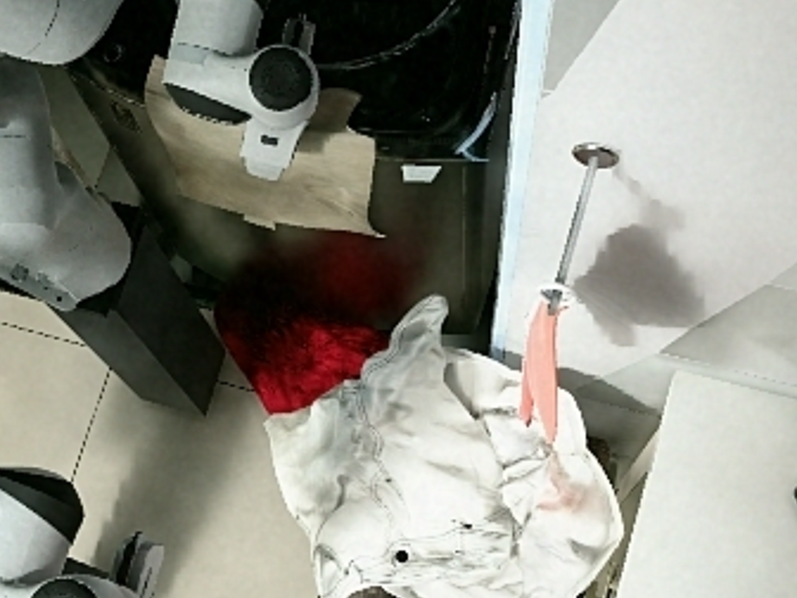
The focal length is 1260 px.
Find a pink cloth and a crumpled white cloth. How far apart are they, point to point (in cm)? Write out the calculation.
Pink cloth: at (544, 380), depth: about 117.0 cm
Crumpled white cloth: at (354, 466), depth: about 169.8 cm
Offset in the image plane: about 15.5 cm
Depth offset = 169.8 - 117.0 = 52.8 cm
Total distance = sqrt(offset in the image plane^2 + depth offset^2) = sqrt(15.5^2 + 52.8^2) = 55.0 cm
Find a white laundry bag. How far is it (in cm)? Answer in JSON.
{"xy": [613, 542], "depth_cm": 164.7}
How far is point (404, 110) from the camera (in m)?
1.667
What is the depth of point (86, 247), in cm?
174.0
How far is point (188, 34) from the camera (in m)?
1.420
